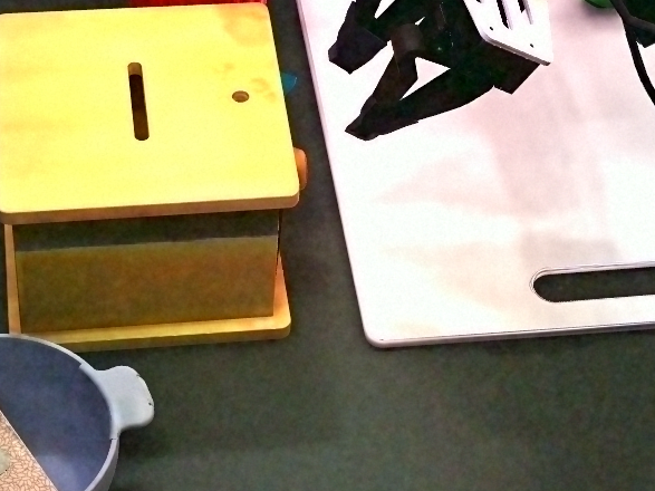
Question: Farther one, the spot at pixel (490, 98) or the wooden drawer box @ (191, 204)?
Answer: The spot at pixel (490, 98)

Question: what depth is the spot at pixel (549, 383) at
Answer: 1.001 metres

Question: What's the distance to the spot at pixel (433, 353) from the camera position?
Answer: 1.011 metres

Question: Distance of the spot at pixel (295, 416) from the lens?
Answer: 0.977 metres

